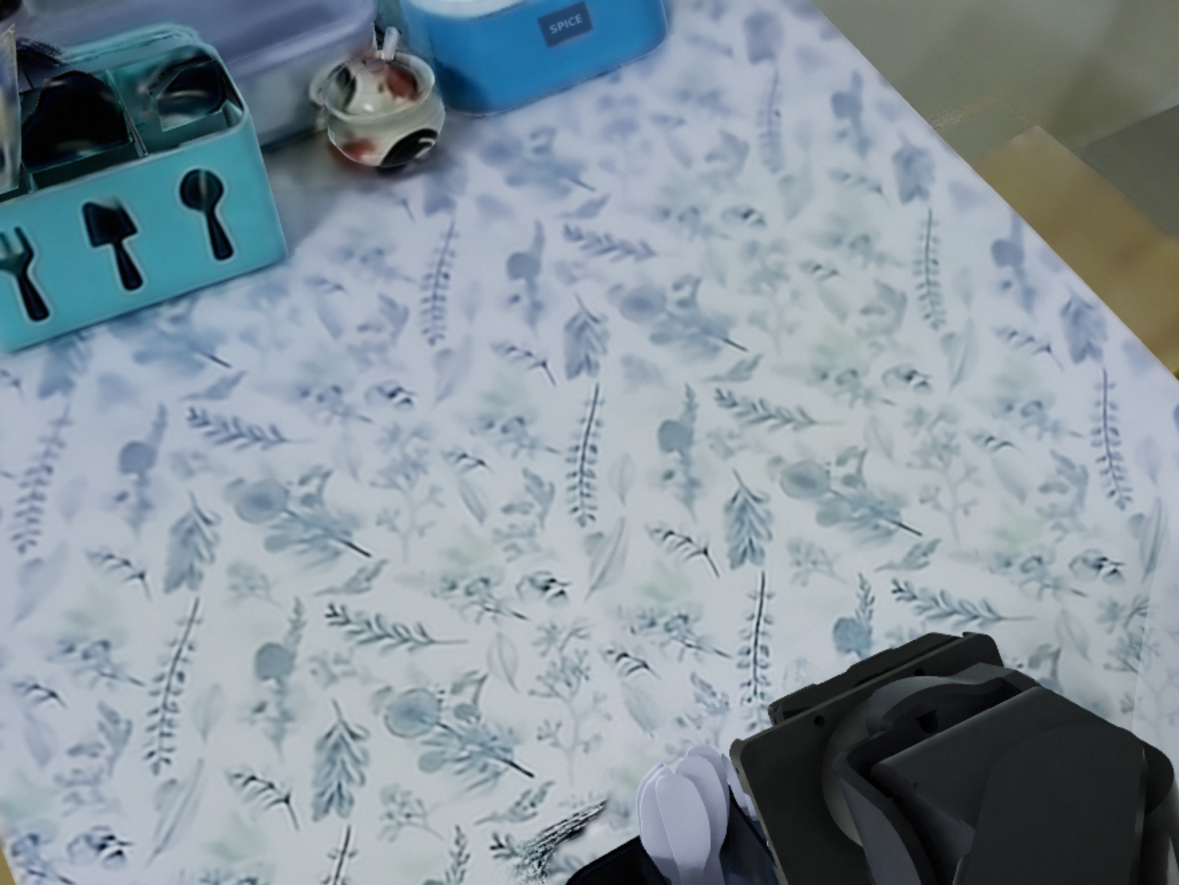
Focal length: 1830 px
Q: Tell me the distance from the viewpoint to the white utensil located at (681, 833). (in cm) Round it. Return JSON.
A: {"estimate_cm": 78}
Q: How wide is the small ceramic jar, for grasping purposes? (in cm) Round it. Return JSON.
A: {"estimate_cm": 8}
